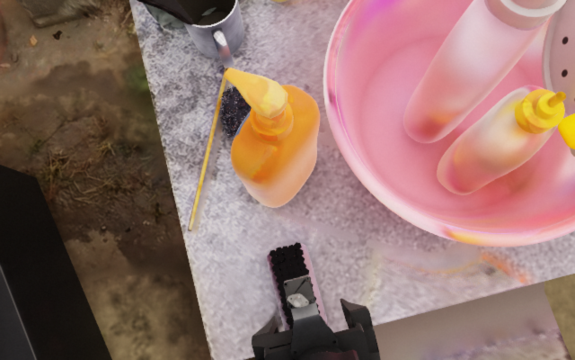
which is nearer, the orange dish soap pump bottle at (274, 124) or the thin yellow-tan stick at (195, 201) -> the orange dish soap pump bottle
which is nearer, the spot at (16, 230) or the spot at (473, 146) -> the spot at (473, 146)
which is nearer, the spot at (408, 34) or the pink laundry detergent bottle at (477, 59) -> the pink laundry detergent bottle at (477, 59)
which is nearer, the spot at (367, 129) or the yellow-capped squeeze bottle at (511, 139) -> the yellow-capped squeeze bottle at (511, 139)
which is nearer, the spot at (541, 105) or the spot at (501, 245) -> the spot at (541, 105)
